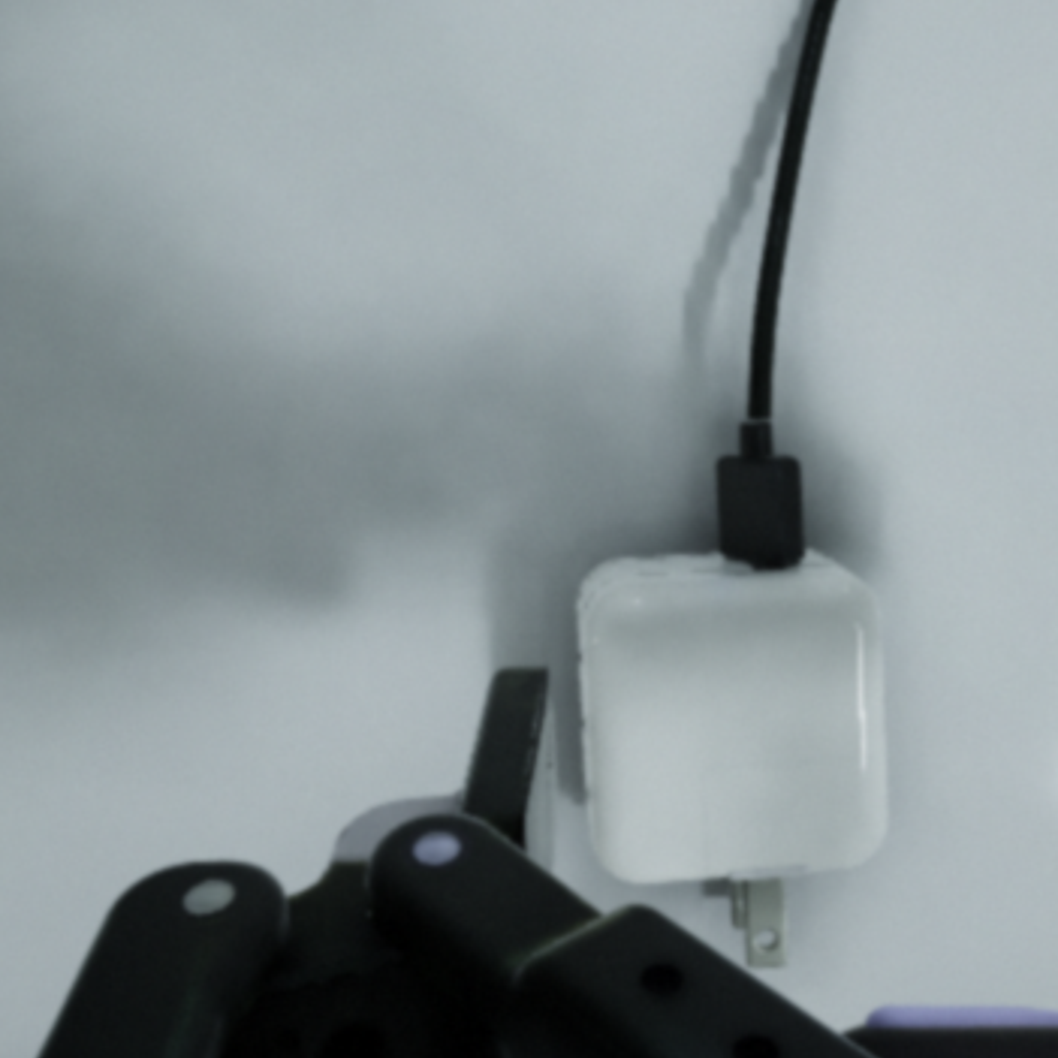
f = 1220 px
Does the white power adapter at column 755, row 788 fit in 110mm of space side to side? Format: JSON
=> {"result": true}
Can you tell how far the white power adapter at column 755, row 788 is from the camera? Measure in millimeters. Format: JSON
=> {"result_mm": 179}
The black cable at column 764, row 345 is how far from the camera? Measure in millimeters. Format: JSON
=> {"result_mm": 191}
